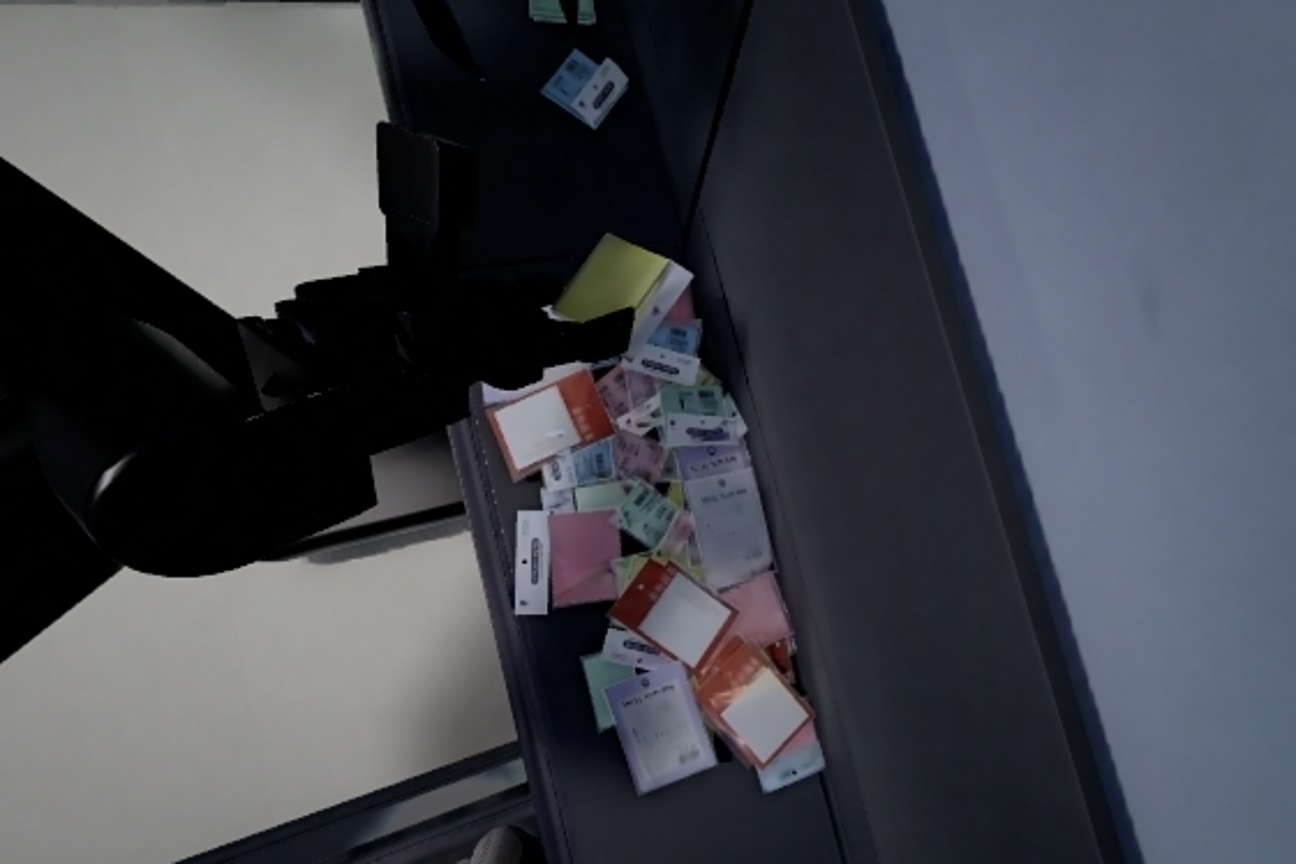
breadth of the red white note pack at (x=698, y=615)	127 mm
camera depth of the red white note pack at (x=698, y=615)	583 mm
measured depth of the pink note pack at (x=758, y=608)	610 mm
